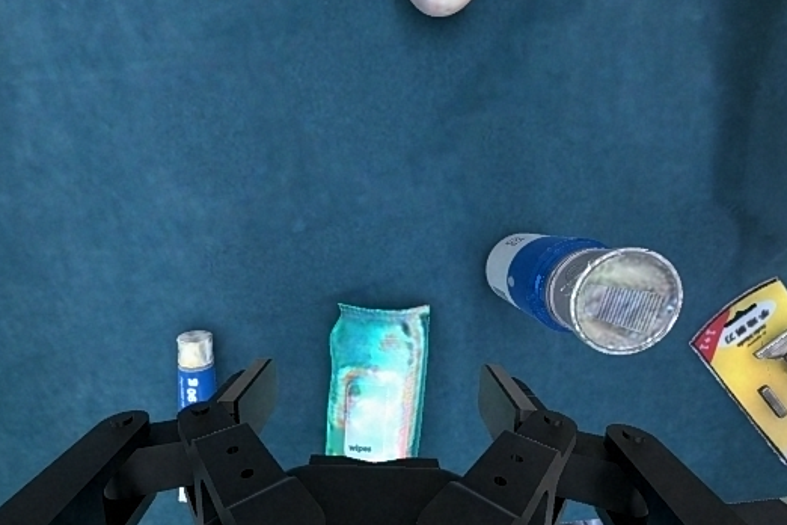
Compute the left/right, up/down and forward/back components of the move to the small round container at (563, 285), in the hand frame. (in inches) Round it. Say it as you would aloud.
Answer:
Four inches right / one inch up / two inches forward.
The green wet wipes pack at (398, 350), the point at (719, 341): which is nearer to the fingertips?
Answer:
The green wet wipes pack at (398, 350).
